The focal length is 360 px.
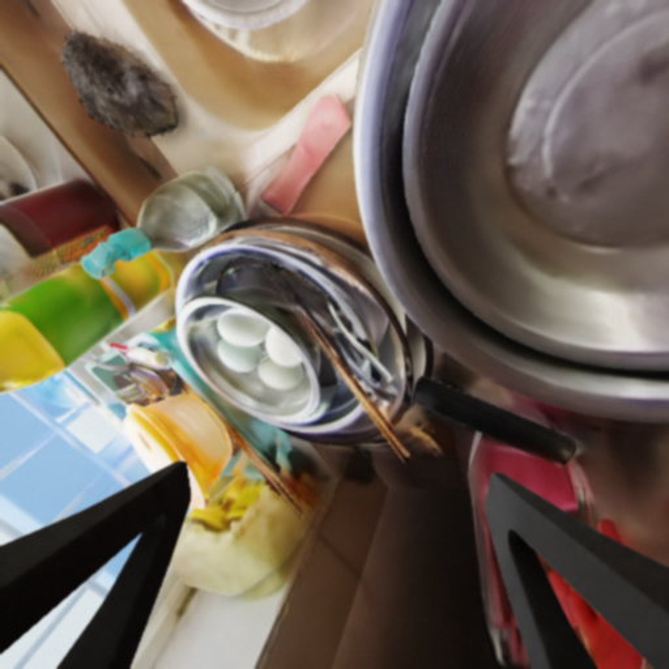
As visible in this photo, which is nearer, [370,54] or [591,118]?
[370,54]

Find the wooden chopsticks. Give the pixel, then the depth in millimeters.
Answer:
[327, 345], 351 millimeters

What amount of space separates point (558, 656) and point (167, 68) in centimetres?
49.4

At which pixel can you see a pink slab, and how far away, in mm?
(320, 135), 337 mm

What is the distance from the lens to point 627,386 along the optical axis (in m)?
0.271

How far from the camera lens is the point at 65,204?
381 millimetres

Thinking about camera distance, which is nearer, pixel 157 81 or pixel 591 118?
pixel 591 118

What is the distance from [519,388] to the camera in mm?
292

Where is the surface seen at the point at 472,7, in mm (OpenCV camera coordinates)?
(74, -177, 195)

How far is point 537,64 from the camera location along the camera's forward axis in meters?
0.250

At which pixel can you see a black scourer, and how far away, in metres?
(116,90), 0.357 metres

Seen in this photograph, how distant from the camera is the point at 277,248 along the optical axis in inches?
12.73

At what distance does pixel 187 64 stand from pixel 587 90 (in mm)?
371

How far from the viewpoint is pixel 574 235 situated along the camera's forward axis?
30.2 cm

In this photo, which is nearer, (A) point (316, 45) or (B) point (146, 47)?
(B) point (146, 47)

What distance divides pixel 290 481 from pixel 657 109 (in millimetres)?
552

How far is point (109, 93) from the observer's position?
358mm

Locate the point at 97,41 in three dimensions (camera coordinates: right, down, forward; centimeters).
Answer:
(-23.2, -28.7, 35.4)

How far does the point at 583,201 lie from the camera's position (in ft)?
0.946

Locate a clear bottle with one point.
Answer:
(174, 213)

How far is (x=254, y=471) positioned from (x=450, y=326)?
0.368 meters
